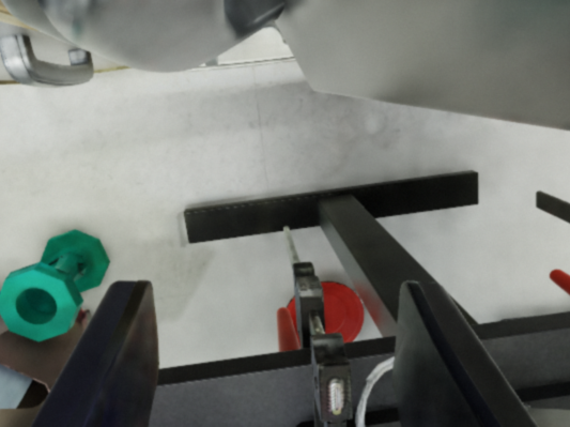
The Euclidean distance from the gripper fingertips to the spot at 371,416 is 9.9 inches.
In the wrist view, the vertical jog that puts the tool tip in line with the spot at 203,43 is 1.9 inches up.
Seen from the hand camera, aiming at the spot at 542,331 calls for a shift down.
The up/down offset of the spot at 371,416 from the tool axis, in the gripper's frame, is 7.1 inches down.
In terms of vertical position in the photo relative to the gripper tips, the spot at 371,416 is further down.
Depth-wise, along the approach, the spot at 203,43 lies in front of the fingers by 0.3 inches.
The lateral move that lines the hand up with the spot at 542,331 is 6.8 inches right.
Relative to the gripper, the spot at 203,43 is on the left.
